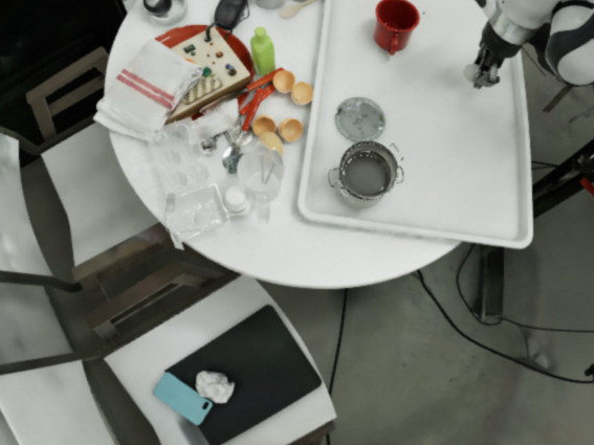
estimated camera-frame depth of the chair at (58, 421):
0.9 m
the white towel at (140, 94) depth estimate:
0.9 m
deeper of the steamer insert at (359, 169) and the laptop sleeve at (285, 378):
the laptop sleeve
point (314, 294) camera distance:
1.6 m
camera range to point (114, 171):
1.3 m
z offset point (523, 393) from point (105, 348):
0.4 m
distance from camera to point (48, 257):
1.6 m
